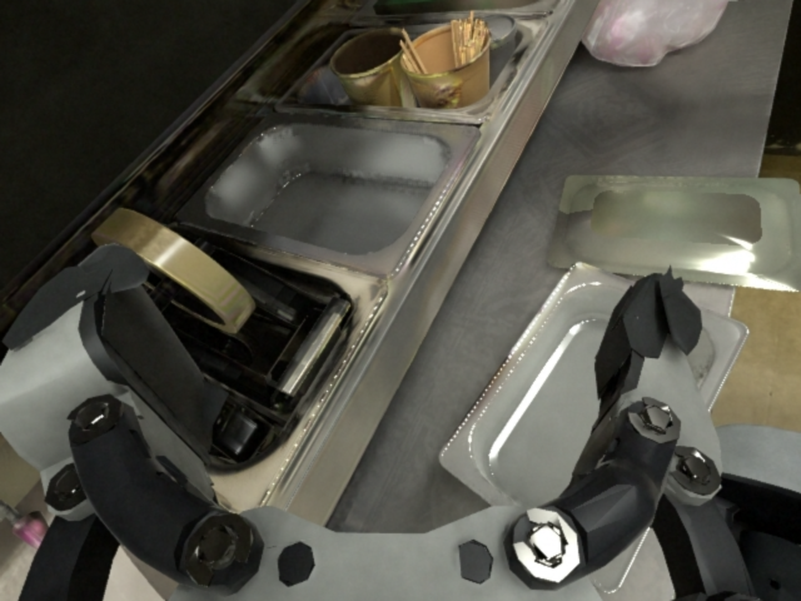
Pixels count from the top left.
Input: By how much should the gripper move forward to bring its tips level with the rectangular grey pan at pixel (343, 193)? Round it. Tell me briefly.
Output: About 31cm, forward only.
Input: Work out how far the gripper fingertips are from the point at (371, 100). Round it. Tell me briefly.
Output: 36cm in a straight line.
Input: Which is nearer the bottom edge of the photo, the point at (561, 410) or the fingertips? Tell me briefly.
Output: The point at (561, 410) is nearer the bottom of the photo than the fingertips.
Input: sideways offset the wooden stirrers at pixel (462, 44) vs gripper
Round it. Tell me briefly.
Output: It's 6cm to the right.
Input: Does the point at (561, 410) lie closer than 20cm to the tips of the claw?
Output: no
